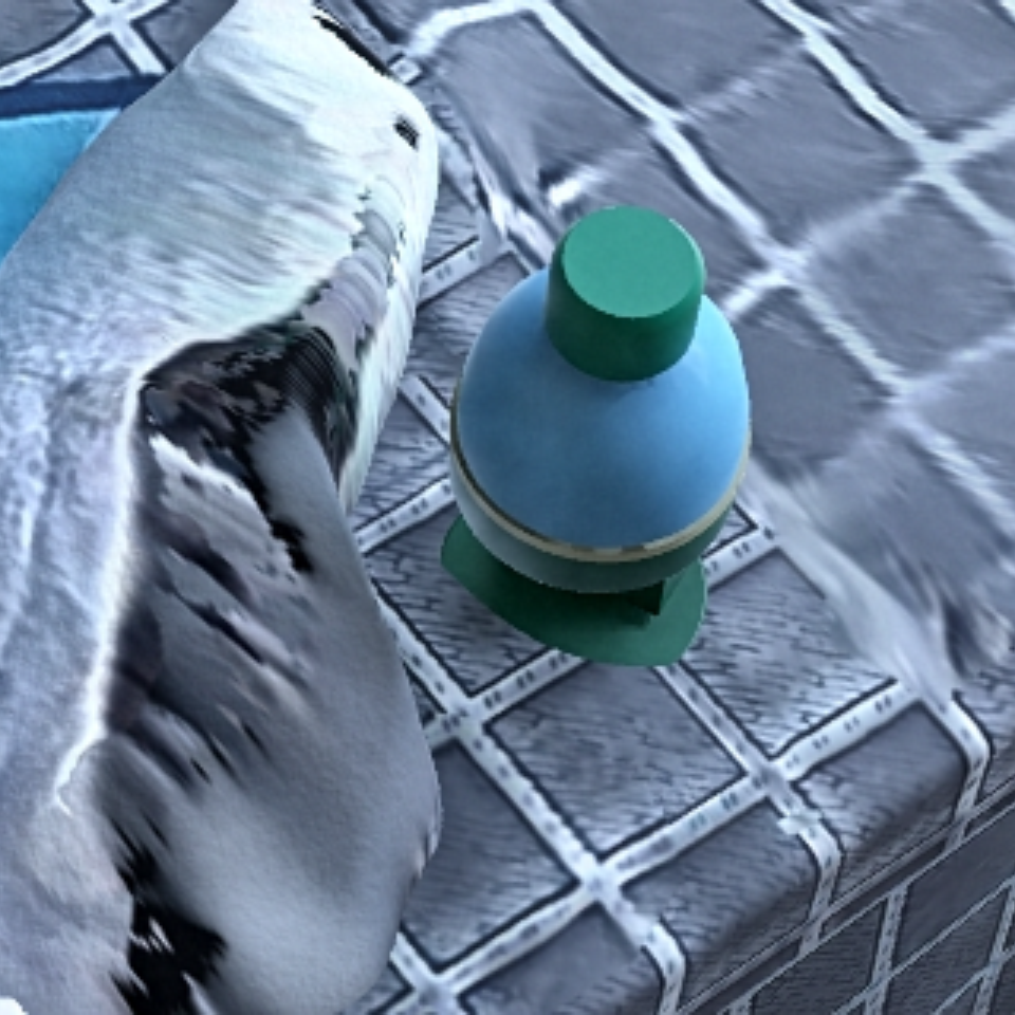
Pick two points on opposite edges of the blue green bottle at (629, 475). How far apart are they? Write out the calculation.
Actual span: about 5.4 cm
Edges: (450, 443), (735, 494)
Span in the image = sqrt((735 - 450)^2 + (494 - 443)^2) = 290 px
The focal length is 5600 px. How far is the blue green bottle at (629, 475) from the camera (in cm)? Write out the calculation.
Depth = focal length * actual span / span in the image = 5600 * 5.4 / 290 = 104.3 cm
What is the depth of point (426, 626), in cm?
109.5
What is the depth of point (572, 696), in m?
1.089
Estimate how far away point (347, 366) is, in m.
1.097
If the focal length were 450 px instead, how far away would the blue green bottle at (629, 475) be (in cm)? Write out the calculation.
Depth = focal length * actual span / span in the image = 450 * 5.4 / 290 = 8.4 cm
